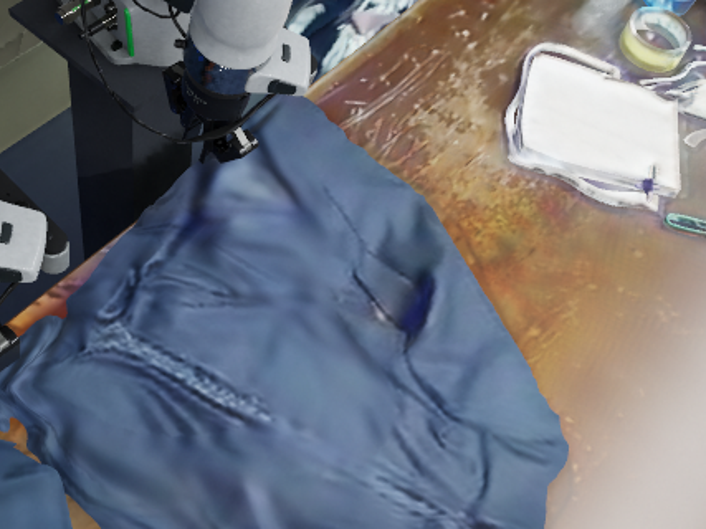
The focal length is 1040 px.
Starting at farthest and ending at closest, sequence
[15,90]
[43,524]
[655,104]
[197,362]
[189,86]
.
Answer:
[15,90] > [655,104] > [197,362] > [189,86] > [43,524]

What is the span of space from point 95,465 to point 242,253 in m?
0.310

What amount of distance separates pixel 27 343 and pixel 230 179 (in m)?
0.326

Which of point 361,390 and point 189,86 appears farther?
point 361,390

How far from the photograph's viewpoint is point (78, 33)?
1391 millimetres

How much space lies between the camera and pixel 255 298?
1.217m

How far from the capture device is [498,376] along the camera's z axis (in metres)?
1.216

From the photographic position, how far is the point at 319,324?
121.2 cm

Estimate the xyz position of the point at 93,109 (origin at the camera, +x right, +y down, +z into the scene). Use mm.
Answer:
(-381, -227, 1525)

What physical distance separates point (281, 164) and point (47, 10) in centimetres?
39.5

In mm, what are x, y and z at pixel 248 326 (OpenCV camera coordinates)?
(-120, 71, 1195)

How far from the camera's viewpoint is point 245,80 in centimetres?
104.1

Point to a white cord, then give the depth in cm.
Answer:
[519,162], 139.8 cm

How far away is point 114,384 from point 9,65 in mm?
1174

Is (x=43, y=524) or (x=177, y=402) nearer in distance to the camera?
(x=43, y=524)

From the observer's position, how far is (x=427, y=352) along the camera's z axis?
1.215 m

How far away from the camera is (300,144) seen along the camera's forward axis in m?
1.355

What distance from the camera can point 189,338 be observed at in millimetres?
1174

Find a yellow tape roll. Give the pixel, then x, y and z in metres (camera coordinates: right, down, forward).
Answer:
(683, 38), at (0.493, -0.337, 1.560)
